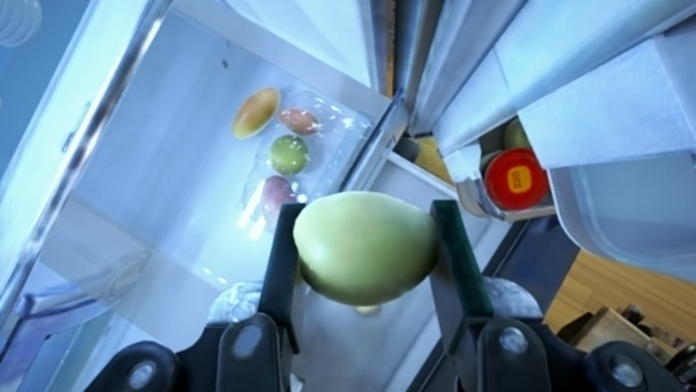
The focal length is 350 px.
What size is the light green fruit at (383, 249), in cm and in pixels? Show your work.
Actual size ~ 3.7 cm
Edges: (298, 249), (438, 249)
Apparent size = 438 - 298 = 140 px
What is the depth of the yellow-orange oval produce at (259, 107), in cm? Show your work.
Actual size ~ 8.8 cm
Edges: (237, 137), (274, 88)
Apparent size = sqrt((274 - 237)**2 + (137 - 88)**2) = 61 px
Depth = focal length * actual size / apparent size = 350 * 8.8 / 61 = 50.5 cm
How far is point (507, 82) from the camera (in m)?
0.19
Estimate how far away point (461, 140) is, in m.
0.34
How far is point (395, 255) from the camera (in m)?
0.08
